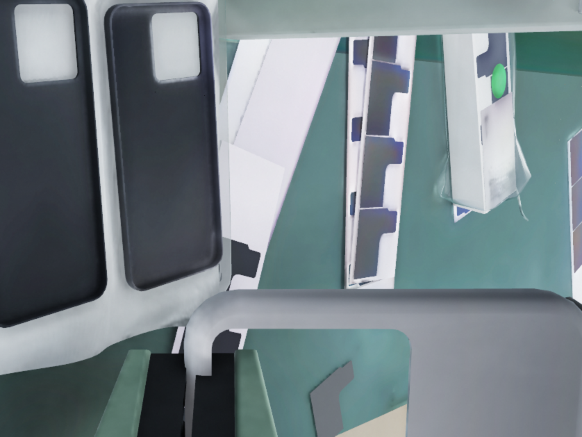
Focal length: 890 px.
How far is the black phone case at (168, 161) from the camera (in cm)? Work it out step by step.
Physical size ≈ 17.3 cm
Opposite edges: (155, 2), (179, 279)
Size in the image = √((179 − 155)² + (279 − 2)²) = 278 px
Depth = focal length × physical size ÷ size in the image = 890 × 17.3 ÷ 278 = 55.4 cm
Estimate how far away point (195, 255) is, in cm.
58.9
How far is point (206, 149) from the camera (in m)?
0.58
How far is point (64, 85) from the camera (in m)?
0.49
